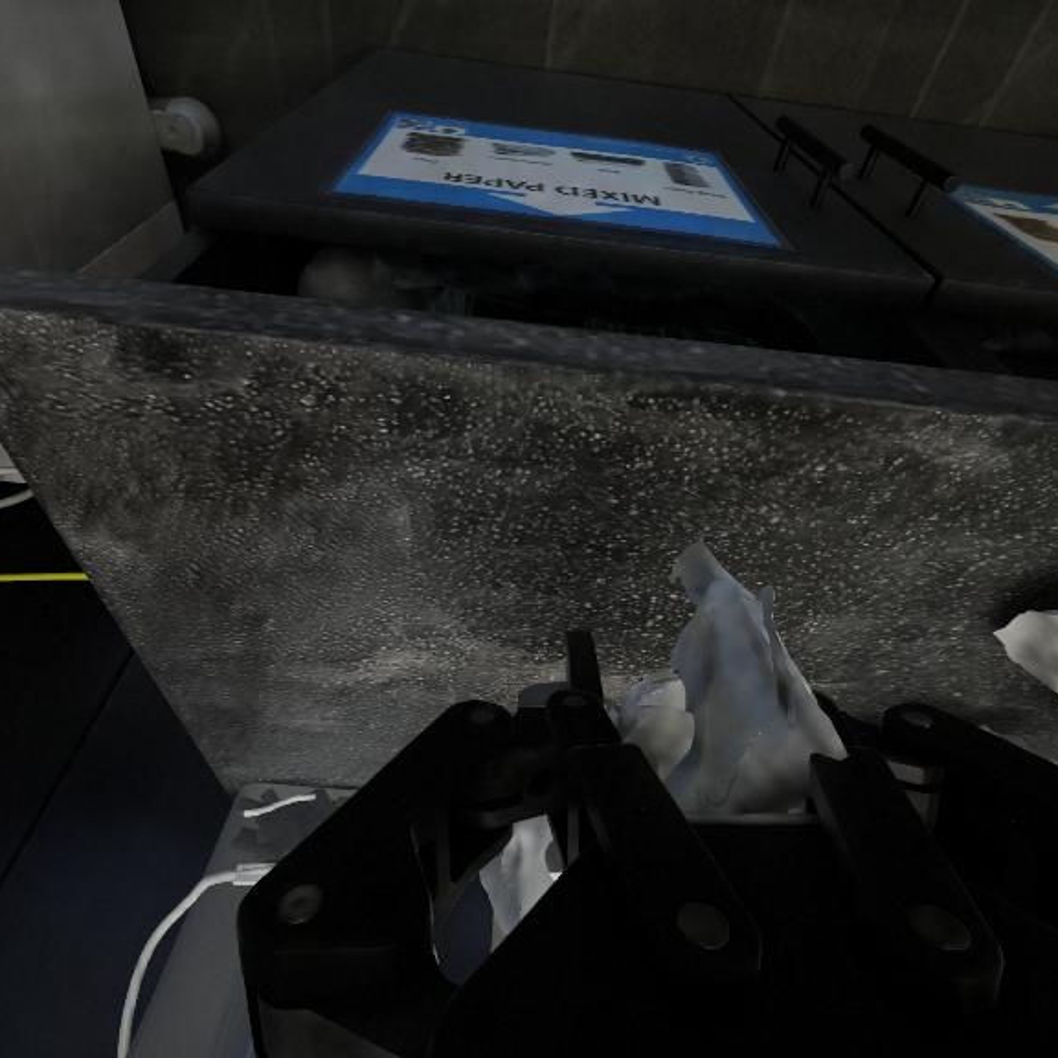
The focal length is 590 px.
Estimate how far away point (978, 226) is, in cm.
45.8
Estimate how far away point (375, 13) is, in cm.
80.2
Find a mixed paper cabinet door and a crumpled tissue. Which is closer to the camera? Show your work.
Mixed paper cabinet door: at (430, 129), depth ≈ 48.4 cm
Crumpled tissue: at (711, 726), depth ≈ 11.1 cm
Compare the depths: 11.1 < 48.4
Closer to the camera: crumpled tissue
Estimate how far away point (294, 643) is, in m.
0.35
